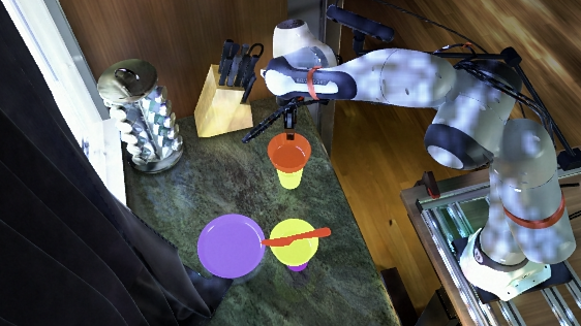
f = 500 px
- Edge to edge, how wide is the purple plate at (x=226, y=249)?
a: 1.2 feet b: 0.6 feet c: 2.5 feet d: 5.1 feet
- b: 0.6 feet
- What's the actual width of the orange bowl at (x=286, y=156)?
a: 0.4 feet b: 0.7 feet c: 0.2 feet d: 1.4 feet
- a: 0.4 feet
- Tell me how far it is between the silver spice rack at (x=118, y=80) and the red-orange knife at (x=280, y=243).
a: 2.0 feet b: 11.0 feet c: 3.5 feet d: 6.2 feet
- a: 2.0 feet
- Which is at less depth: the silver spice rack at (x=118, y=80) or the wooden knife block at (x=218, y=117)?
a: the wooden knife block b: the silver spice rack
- b: the silver spice rack
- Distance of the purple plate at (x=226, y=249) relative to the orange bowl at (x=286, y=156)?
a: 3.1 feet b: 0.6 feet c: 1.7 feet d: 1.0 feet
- d: 1.0 feet
